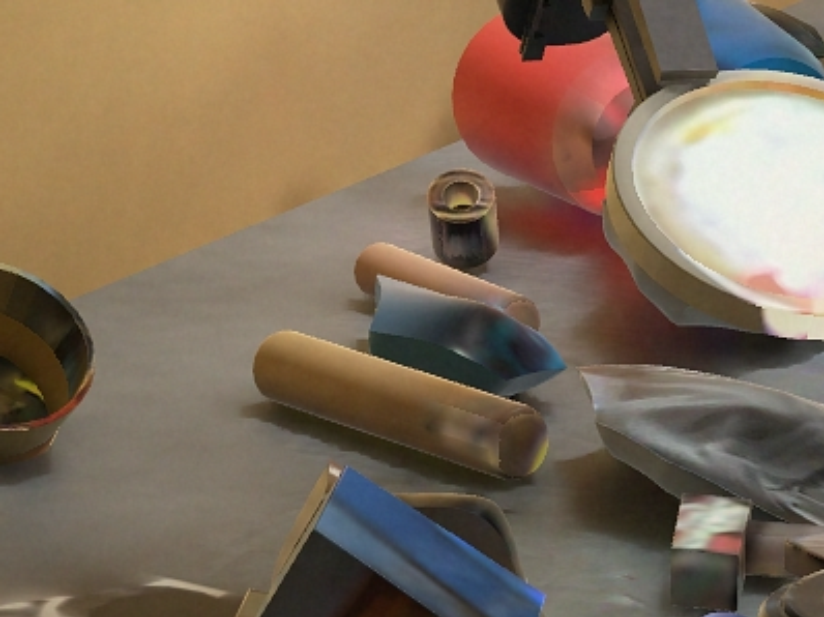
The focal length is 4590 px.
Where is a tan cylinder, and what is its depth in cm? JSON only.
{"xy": [429, 421], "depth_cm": 172.6}
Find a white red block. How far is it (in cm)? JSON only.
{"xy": [702, 572], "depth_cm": 156.5}
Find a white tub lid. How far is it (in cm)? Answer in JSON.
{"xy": [781, 172], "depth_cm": 141.0}
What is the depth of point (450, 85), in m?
2.42
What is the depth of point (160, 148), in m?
2.12
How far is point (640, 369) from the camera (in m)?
1.75
